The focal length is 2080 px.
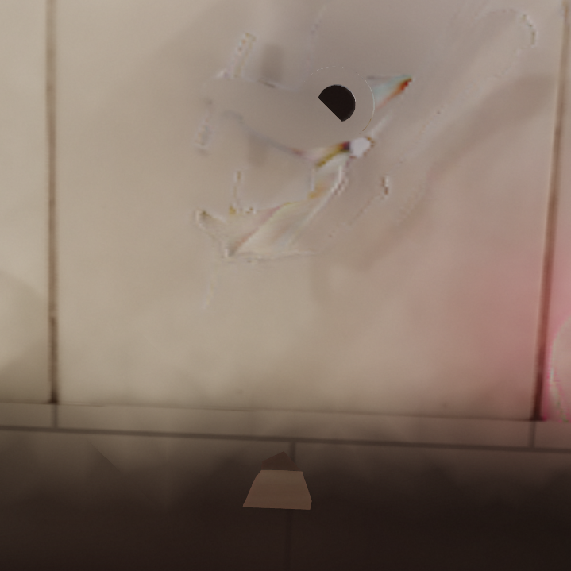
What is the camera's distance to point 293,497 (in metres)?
1.376

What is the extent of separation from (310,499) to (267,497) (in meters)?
0.028

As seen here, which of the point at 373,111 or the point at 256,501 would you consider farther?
the point at 256,501

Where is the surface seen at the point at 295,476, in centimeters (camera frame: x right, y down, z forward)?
(0.6, 12.6, 137.2)

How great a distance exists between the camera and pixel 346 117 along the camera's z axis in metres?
1.293

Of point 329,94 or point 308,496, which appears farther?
point 308,496

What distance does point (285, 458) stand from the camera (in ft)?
4.487

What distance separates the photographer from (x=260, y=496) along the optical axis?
1377 mm

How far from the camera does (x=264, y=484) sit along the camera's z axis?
4.507 feet

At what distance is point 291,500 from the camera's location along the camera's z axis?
1.377 m

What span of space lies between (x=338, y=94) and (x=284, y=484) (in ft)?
0.876

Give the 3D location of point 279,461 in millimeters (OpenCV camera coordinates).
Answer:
(-4, 116, 1368)

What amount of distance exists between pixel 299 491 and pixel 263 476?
0.085ft

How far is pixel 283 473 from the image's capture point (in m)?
1.371

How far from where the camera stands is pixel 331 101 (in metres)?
1.289

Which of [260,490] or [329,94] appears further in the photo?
[260,490]

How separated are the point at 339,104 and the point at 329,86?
13mm

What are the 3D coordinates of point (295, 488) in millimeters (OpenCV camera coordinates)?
(7, 134, 1374)

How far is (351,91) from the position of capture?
1.287 meters
